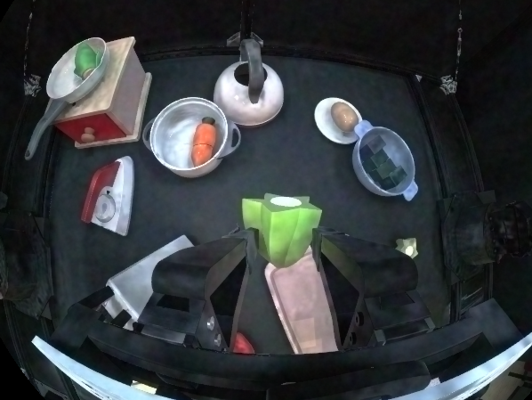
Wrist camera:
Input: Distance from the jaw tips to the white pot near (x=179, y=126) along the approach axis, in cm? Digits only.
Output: 23.8
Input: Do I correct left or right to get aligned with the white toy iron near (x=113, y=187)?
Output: left
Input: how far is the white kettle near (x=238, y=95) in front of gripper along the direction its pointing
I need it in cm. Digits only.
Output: 22.6
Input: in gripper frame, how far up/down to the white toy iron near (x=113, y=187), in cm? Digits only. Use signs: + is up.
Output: -2.7
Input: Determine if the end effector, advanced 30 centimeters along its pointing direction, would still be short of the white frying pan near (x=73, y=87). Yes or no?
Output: no
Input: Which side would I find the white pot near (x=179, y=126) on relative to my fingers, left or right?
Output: left
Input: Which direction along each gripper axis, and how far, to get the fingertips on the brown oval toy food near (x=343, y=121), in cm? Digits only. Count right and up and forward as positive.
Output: 10.1, 4.5, 26.5
